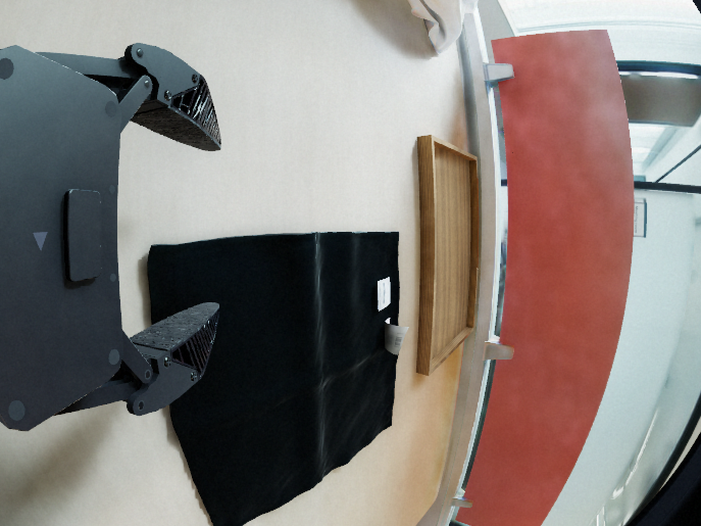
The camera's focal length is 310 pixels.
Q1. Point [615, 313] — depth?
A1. About 50.7 centimetres.

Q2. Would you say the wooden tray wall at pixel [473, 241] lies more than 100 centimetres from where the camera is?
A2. no

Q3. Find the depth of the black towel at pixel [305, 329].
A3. Around 28.7 centimetres.

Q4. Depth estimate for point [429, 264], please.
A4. Close to 47.0 centimetres.

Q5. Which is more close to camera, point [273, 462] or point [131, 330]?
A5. Point [131, 330] is nearer.

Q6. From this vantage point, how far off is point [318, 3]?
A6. About 26.7 centimetres from the camera.

